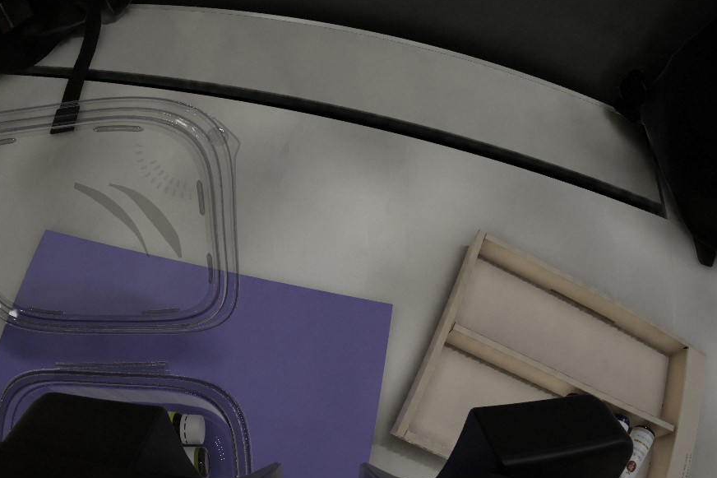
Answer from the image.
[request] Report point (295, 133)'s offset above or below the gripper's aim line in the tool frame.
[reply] 8.7 cm up.
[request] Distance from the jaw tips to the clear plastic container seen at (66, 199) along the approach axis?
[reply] About 8.6 cm.
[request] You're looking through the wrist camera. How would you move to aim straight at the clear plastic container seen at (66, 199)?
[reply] 13.3 cm left and 8.2 cm up.
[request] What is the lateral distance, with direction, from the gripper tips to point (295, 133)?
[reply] 2.6 cm left.
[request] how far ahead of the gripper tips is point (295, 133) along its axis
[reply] About 32.0 cm.
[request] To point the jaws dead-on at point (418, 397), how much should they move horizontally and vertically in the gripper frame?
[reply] 6.6 cm right and 6.7 cm down.
